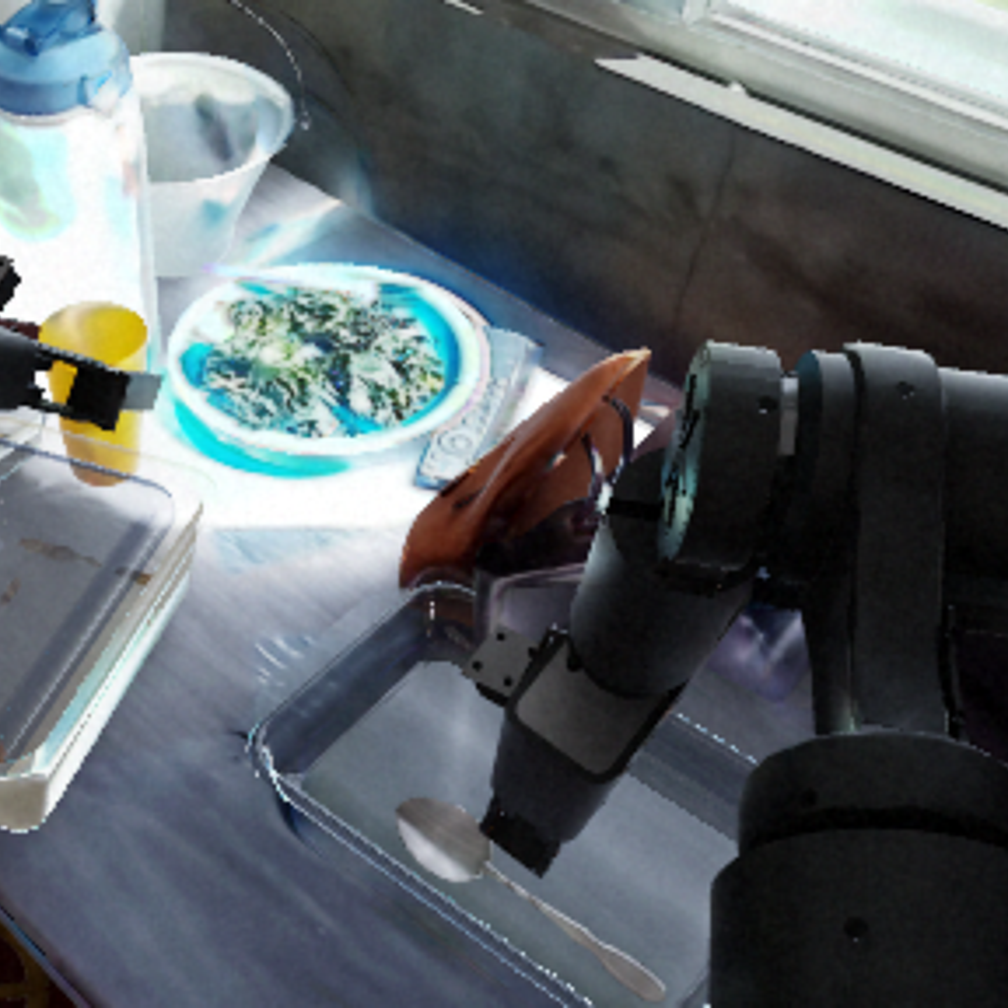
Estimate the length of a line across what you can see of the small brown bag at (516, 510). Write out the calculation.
Physical span ≈ 18.0 cm
Edges: (430, 584), (640, 407)
Span in the image = √((640 − 430)² + (584 − 407)²) = 275 px
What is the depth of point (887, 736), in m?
0.306
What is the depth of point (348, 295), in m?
1.220
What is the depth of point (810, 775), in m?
0.310
